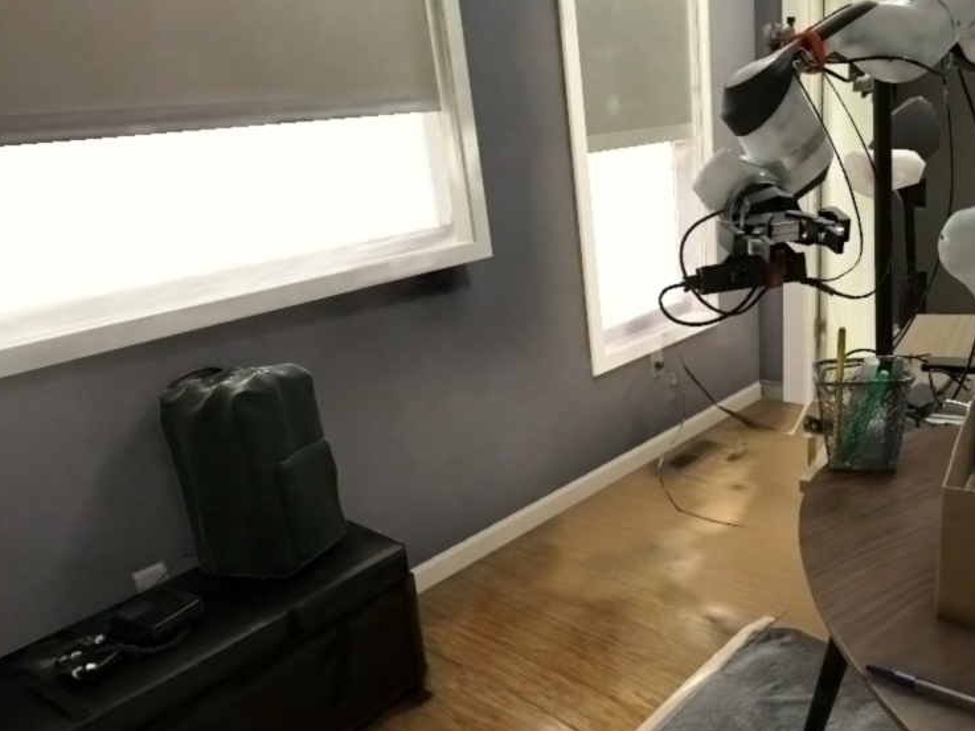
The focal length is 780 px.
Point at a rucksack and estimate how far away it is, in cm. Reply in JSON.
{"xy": [238, 432], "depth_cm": 171.9}
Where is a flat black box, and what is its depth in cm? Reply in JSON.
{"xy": [167, 619], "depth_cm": 164.0}
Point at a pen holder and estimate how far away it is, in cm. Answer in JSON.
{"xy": [859, 464], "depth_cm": 87.2}
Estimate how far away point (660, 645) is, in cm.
213.8
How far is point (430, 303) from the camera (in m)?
2.442
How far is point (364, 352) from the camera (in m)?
2.271
